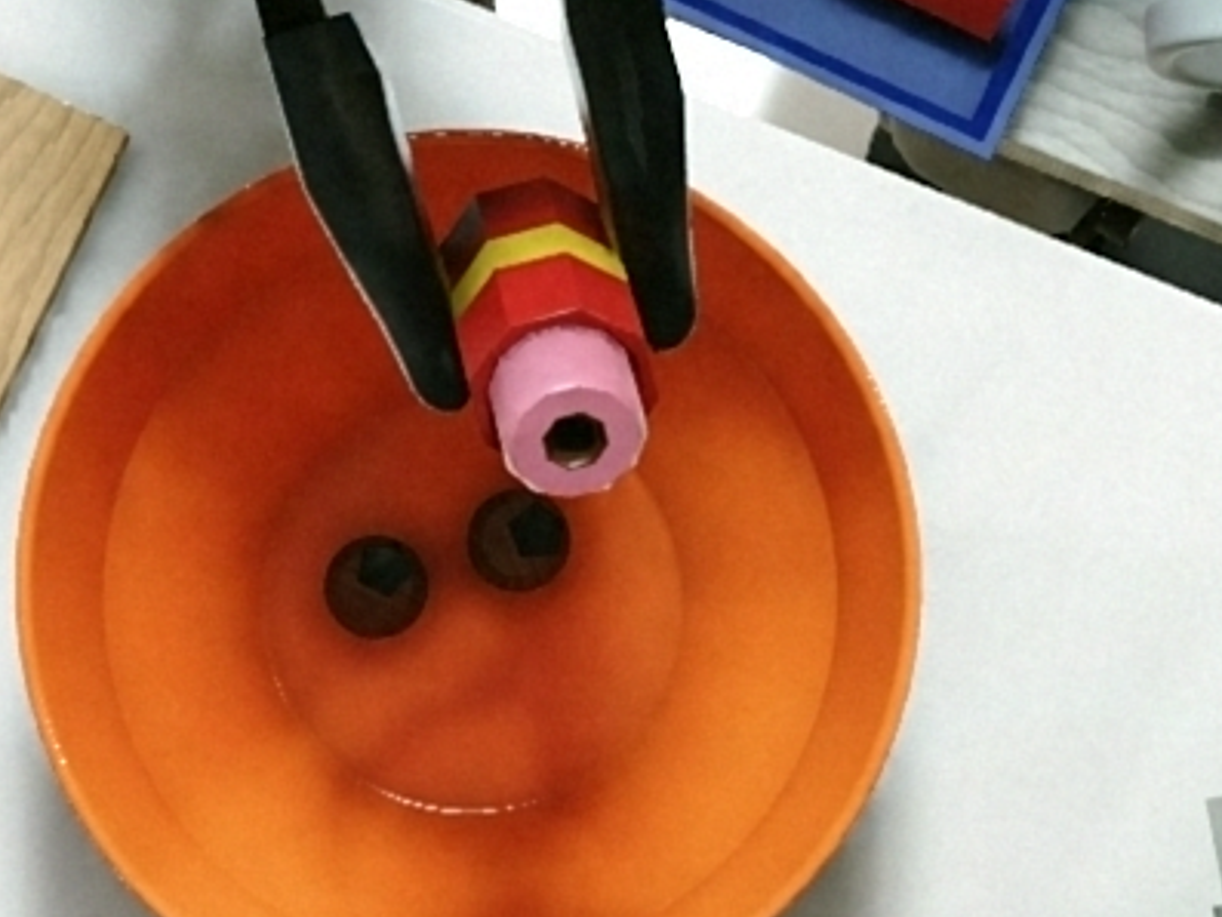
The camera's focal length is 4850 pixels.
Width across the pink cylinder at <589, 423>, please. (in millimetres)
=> 21 mm
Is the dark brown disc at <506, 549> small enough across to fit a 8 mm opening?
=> nope
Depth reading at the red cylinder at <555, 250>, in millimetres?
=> 758 mm
